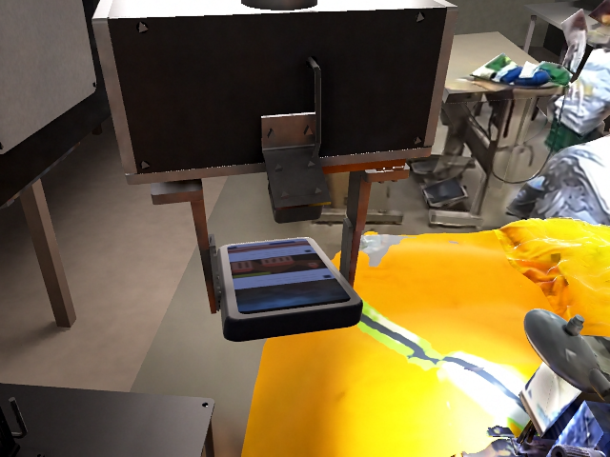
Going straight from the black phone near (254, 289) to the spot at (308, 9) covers 16.9 cm.
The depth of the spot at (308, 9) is 22.2 cm.
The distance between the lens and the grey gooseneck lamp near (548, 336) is 38.5 cm.
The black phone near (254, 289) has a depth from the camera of 31.7 cm.
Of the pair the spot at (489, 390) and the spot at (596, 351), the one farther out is the spot at (489, 390).
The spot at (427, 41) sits 23.8 cm from the camera.
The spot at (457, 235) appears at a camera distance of 100.9 cm.
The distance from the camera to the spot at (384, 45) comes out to 23.4 cm.
